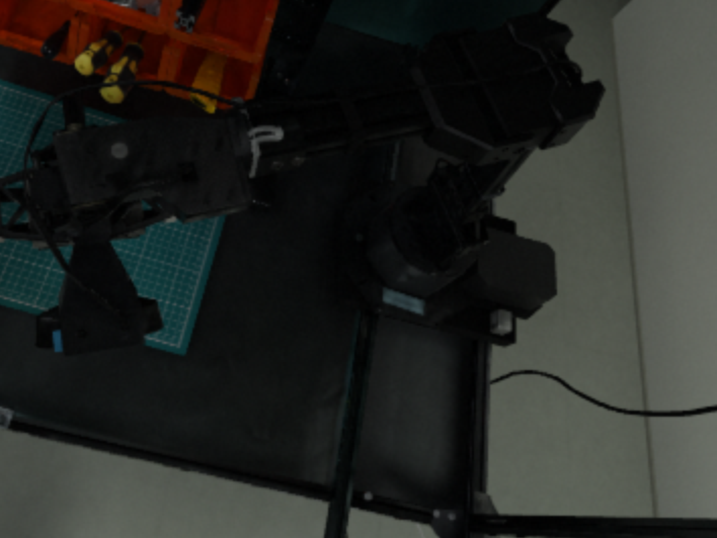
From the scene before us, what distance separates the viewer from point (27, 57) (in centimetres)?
81.6

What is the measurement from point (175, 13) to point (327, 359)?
0.463 metres

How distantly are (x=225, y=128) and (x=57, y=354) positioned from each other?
46.4 cm

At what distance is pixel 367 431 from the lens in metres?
0.823

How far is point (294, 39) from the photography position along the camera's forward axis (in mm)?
825

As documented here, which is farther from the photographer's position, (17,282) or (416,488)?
(416,488)

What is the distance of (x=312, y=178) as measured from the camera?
916mm

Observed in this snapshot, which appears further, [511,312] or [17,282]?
[511,312]

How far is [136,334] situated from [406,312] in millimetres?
457

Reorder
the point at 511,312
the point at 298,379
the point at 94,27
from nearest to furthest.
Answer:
1. the point at 94,27
2. the point at 298,379
3. the point at 511,312

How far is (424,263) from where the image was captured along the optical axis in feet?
2.606

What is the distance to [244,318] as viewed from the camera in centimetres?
80.9

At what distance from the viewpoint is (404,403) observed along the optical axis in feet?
2.800

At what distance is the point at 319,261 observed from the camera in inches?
34.48

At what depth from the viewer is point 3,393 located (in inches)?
26.63

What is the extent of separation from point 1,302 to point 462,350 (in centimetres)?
60.6

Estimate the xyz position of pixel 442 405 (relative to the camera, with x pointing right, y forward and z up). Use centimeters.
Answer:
(10.6, 87.3, -17.8)

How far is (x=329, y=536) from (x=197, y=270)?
35.2 centimetres

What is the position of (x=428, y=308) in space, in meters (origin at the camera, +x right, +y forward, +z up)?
(0.088, 0.859, -0.049)

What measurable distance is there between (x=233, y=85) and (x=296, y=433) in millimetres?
443

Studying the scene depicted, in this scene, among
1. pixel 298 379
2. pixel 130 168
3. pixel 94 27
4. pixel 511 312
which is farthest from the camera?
pixel 511 312

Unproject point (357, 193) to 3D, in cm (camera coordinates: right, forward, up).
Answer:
(-0.4, 88.5, 10.9)

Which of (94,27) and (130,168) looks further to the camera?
(94,27)
